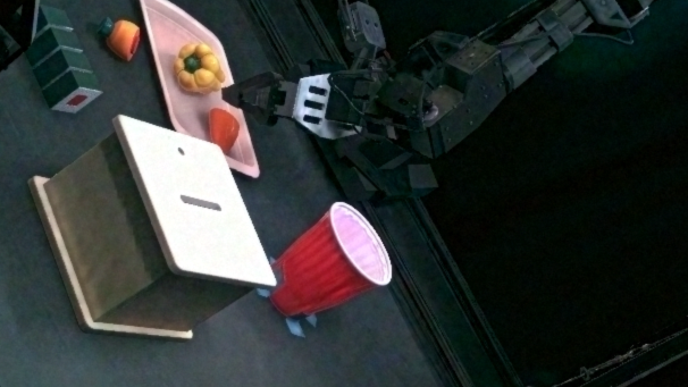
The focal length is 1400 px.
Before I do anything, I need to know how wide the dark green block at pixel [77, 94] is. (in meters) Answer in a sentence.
A gripper closing on the dark green block at pixel [77, 94] needs an opening of about 0.05 m.
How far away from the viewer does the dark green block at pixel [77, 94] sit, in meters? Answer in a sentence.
The estimated depth of the dark green block at pixel [77, 94] from the camera is 1.29 m.
